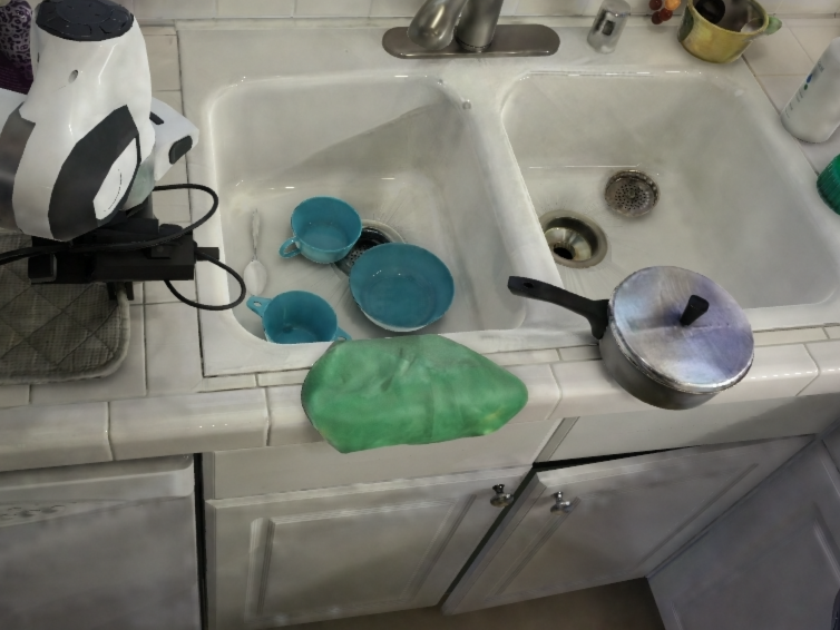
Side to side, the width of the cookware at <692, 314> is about 6 inches.
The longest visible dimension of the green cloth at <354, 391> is 9 inches.
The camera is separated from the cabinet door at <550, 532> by 51 inches.
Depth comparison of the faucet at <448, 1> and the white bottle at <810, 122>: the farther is the white bottle.
